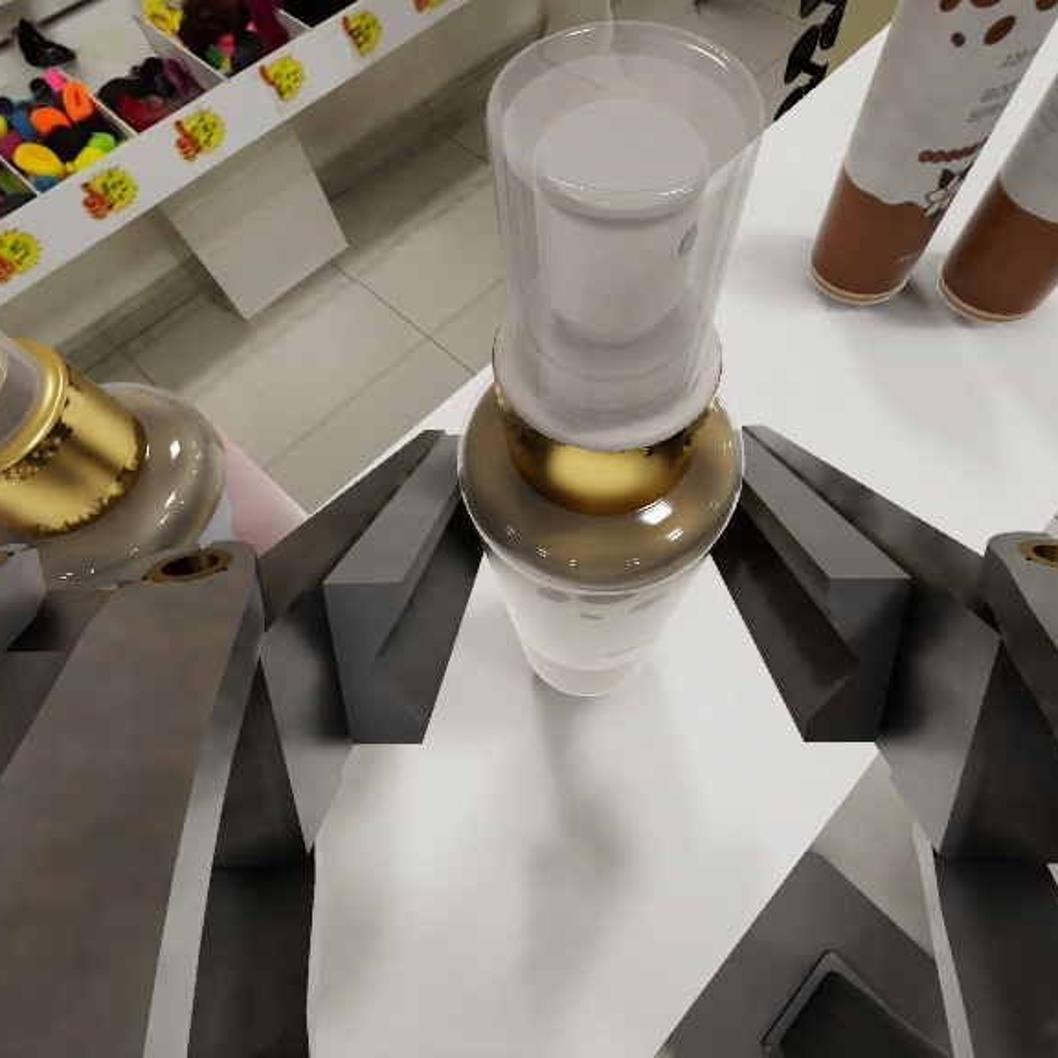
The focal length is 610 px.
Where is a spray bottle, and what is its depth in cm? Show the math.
Pixel: (614, 586)
Edge pixels: (463, 498), (730, 515)
Apparent size = sqrt((730 - 463)**2 + (515 - 498)**2) = 268 px
True size ~ 3.7 cm
Distance from the camera = focal length * true size / apparent size = 610 * 3.7 / 268 = 8.4 cm
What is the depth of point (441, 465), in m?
0.095
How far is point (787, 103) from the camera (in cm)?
74.6
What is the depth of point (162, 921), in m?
0.021
